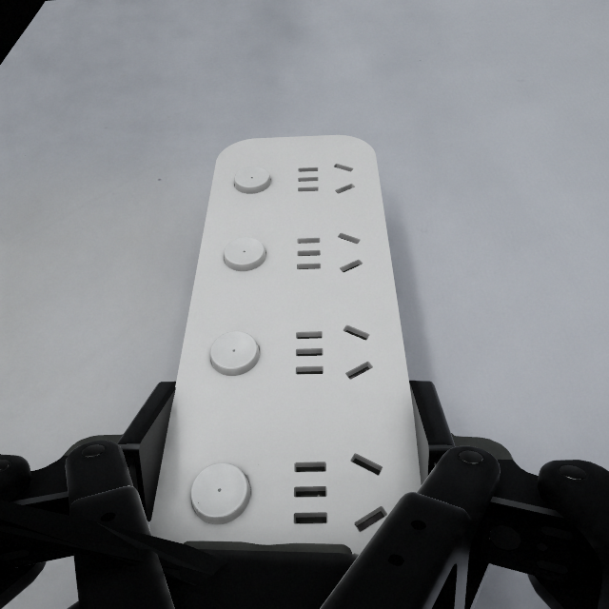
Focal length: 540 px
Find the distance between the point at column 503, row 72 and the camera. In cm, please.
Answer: 34.7 centimeters
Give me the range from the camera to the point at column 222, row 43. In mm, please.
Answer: 398 millimeters
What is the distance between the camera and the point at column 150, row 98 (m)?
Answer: 0.351 meters
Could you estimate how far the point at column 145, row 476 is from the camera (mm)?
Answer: 130 millimeters
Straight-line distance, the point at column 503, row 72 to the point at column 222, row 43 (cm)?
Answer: 19.9 centimeters
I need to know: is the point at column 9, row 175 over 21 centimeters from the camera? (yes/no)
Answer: yes
